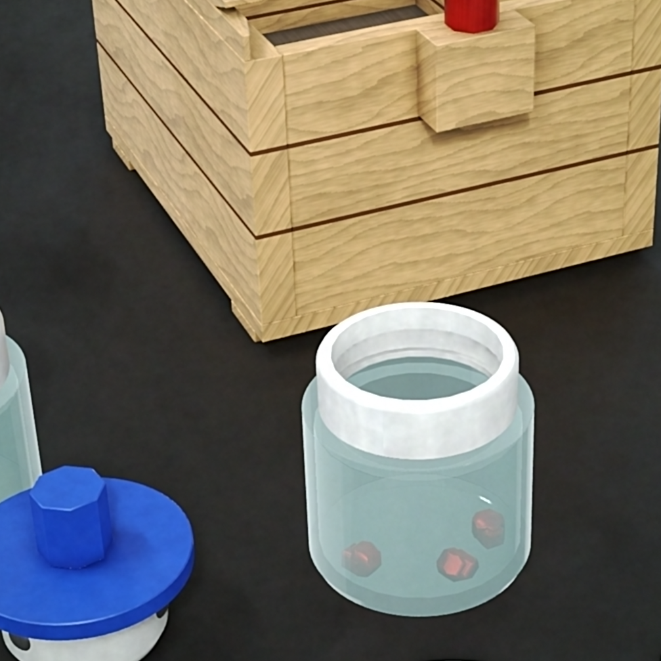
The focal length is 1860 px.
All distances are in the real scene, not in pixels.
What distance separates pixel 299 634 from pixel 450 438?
0.203ft

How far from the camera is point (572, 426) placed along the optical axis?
50.6 cm

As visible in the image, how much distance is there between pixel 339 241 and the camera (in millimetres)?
532

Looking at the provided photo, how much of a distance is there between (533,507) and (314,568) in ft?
0.198

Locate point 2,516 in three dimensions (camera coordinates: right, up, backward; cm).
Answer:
(-7.7, -4.4, -43.8)

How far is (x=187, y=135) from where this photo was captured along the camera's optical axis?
0.563 meters

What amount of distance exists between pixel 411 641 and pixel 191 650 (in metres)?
0.052

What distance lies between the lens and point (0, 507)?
442mm

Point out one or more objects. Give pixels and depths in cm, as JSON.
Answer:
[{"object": "jar", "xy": [396, 497], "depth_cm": 42.1}]

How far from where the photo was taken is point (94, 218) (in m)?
0.618

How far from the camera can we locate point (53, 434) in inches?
20.13

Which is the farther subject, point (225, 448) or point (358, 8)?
point (358, 8)

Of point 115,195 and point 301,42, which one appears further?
point 115,195

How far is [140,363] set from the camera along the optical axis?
541mm

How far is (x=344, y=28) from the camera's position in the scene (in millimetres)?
664

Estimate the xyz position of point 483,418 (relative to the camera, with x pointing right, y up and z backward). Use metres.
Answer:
(0.034, -0.020, -0.419)

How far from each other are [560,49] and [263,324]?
0.116m

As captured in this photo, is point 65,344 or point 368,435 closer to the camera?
point 368,435
